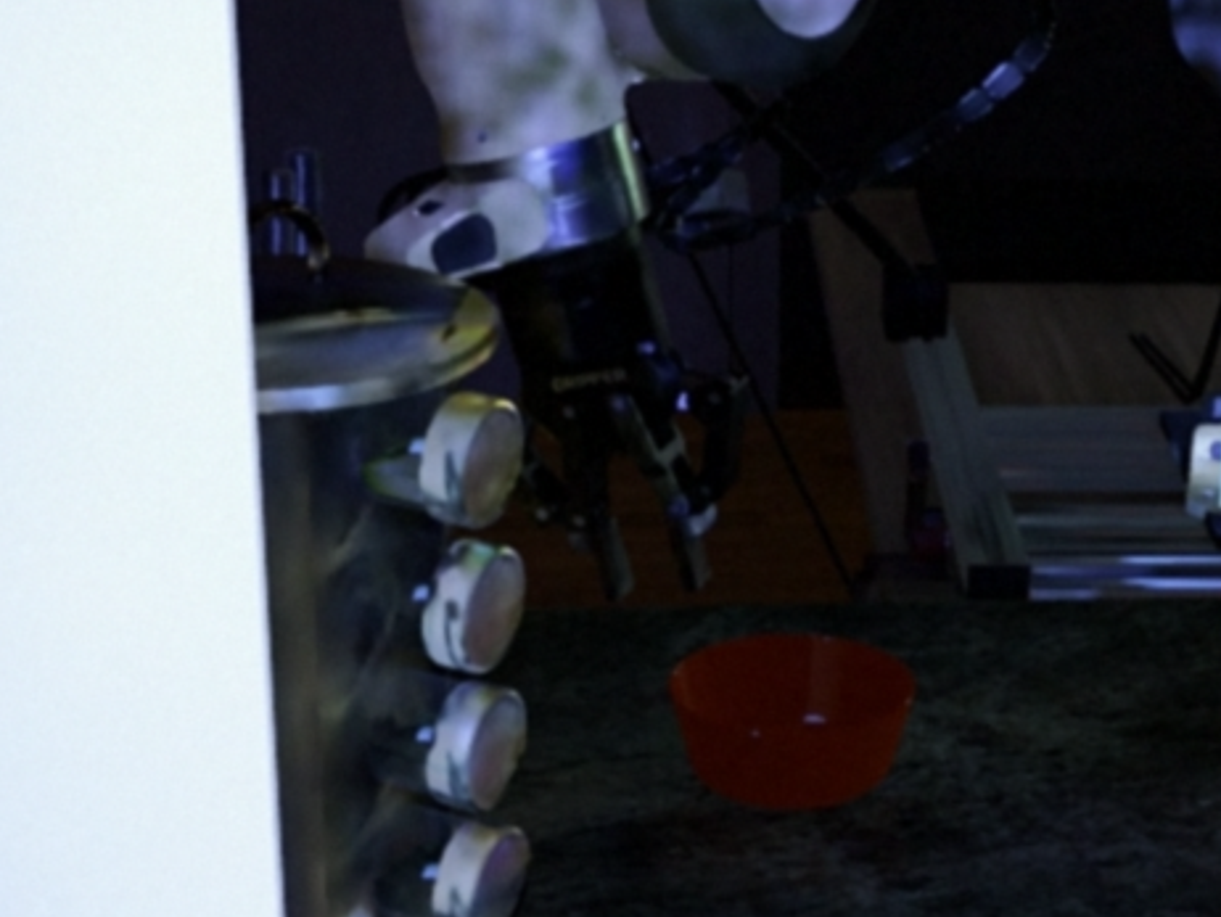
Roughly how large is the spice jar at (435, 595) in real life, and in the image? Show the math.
True size: about 5.9 cm
Opposite edges: (365, 578), (520, 617)
Size in pixels = sqrt((520 - 365)^2 + (617 - 578)^2) = 160 px
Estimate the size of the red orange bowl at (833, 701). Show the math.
True size: about 10.8 cm
Opposite edges: (679, 721), (905, 721)
Size in pixels = 905 - 679 = 226 px
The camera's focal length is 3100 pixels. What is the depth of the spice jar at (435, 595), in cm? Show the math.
Distance from the camera = focal length * true size / size in pixels = 3100 * 5.9 / 160 = 114.3 cm
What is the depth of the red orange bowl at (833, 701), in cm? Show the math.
Distance from the camera = focal length * true size / size in pixels = 3100 * 10.8 / 226 = 148.1 cm
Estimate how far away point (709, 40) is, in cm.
137.1
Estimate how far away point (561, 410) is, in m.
1.47
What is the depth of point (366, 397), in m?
1.05
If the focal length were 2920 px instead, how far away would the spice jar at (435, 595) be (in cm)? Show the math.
Distance from the camera = focal length * true size / size in pixels = 2920 * 5.9 / 160 = 107.7 cm
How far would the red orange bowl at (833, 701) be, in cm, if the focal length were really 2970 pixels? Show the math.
Distance from the camera = focal length * true size / size in pixels = 2970 * 10.8 / 226 = 141.9 cm
